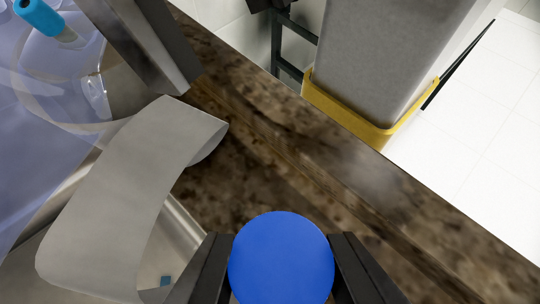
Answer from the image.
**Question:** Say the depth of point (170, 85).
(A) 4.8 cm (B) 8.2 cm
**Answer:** B

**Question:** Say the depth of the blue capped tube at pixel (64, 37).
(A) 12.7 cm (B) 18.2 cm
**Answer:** B

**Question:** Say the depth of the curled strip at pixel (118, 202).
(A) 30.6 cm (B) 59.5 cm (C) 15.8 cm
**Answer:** C

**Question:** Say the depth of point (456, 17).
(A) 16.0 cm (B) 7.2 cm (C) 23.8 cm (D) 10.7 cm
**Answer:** C

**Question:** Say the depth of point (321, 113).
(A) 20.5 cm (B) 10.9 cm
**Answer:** A

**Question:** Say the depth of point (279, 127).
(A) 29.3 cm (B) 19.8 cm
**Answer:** B

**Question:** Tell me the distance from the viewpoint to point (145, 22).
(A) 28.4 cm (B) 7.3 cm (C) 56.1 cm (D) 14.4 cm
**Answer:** B

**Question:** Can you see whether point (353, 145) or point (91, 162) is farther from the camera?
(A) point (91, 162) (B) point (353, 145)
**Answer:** A

